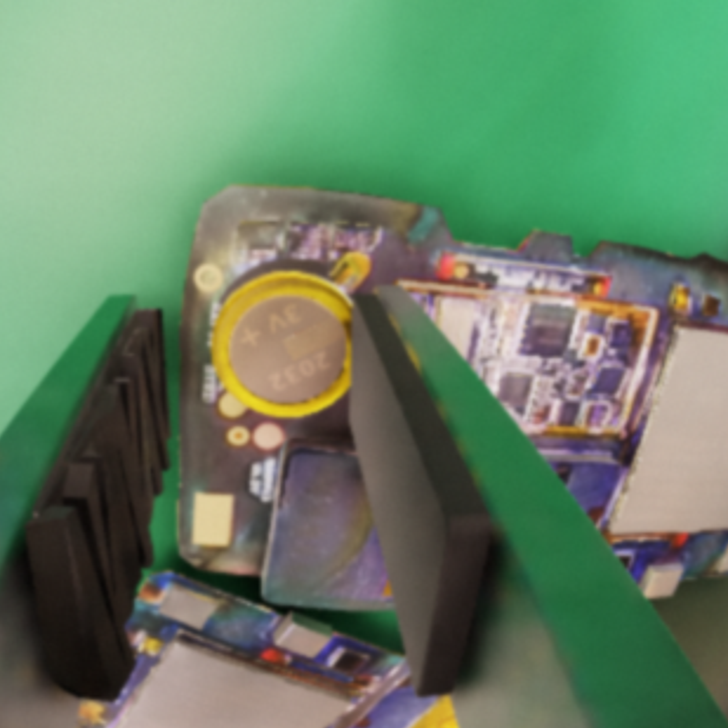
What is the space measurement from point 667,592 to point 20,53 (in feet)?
0.499

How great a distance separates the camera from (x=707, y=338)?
0.328 feet

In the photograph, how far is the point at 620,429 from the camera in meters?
0.108

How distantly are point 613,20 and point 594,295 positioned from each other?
4.2 cm

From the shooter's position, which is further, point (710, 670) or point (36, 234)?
point (710, 670)

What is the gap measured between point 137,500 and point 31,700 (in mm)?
26

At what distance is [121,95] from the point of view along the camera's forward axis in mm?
79

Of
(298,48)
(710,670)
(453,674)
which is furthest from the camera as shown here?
(710,670)

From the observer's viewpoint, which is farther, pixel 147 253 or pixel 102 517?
pixel 147 253

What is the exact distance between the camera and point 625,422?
107 millimetres

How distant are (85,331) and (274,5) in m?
0.050

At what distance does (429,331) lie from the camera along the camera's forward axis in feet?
0.228

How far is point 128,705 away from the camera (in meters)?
0.120

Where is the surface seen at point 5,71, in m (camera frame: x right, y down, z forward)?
(-0.048, -0.042, 0.075)

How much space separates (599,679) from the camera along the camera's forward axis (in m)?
0.028

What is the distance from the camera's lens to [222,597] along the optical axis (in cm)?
11.0

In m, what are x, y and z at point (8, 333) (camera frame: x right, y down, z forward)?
(-0.055, -0.005, 0.090)

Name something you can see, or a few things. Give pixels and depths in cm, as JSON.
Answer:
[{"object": "yellow rimmed round module", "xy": [288, 321], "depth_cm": 8.7}]
